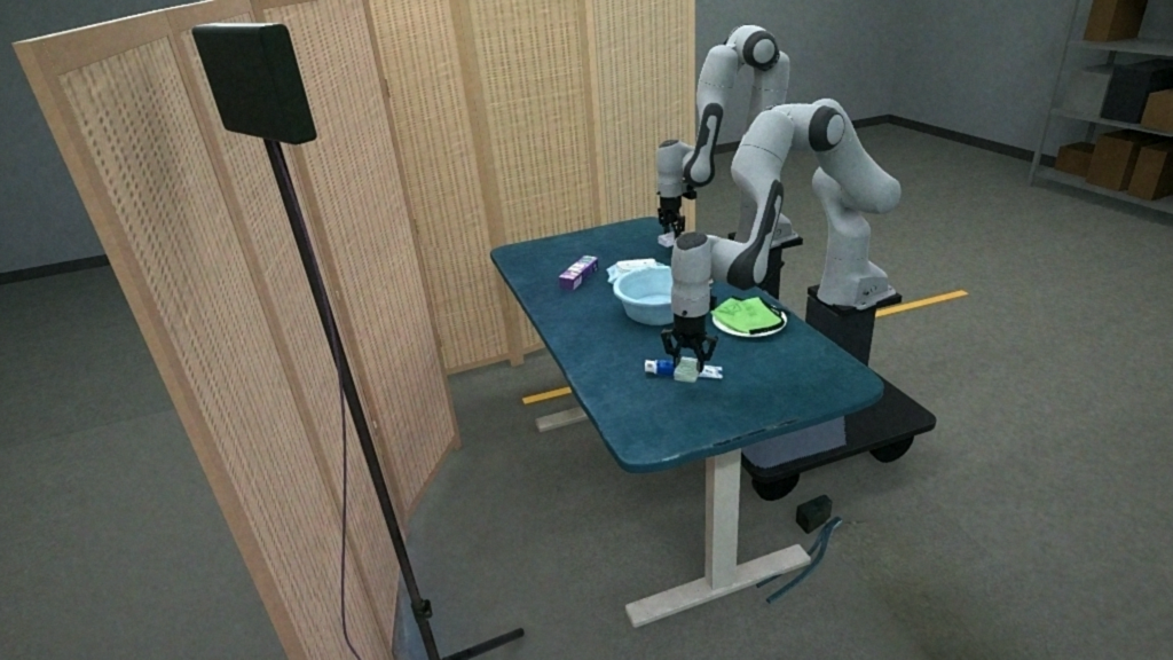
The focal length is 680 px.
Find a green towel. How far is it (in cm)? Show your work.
Pixel: (750, 319)
Opposite edges: (711, 313), (781, 316)
Size in the image = √((781 - 711)² + (316 - 313)²) = 70 px
Actual size ≈ 19.4 cm
Depth = focal length × actual size / size in the image = 680 × 19.4 / 70 = 188.5 cm
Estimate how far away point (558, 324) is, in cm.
205.4
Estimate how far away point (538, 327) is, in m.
2.052
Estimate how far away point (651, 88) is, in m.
2.998
